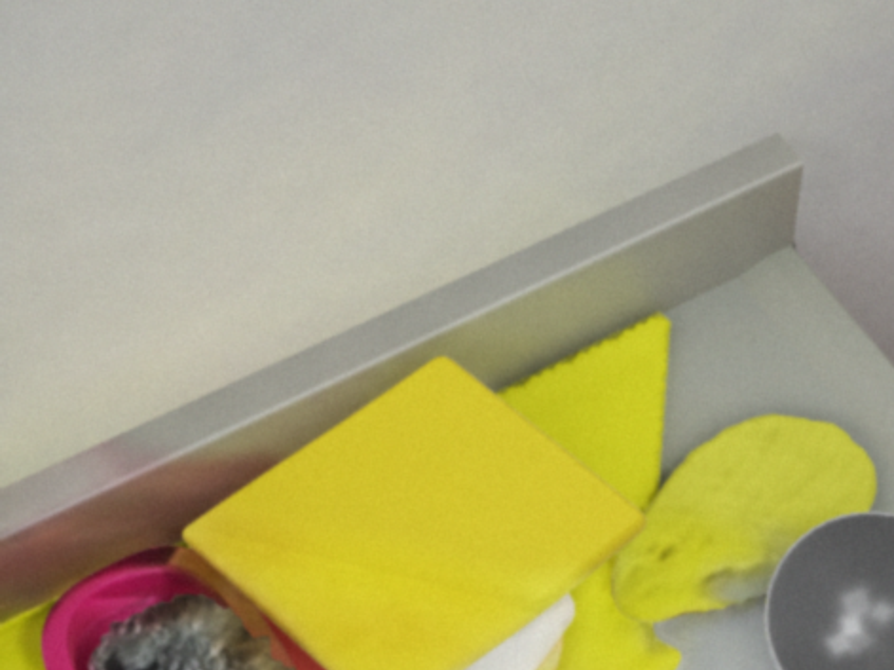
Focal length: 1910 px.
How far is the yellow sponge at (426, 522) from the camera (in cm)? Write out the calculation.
True size ≈ 12.5 cm
Edge pixels: (282, 631), (545, 434)
Size in pixels = √((545 - 282)² + (631 - 434)²) = 329 px
Depth = focal length · true size / size in pixels = 1910 · 12.5 / 329 = 72.6 cm
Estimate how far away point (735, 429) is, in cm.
82.0
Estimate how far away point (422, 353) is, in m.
0.793
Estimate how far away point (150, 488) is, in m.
0.755
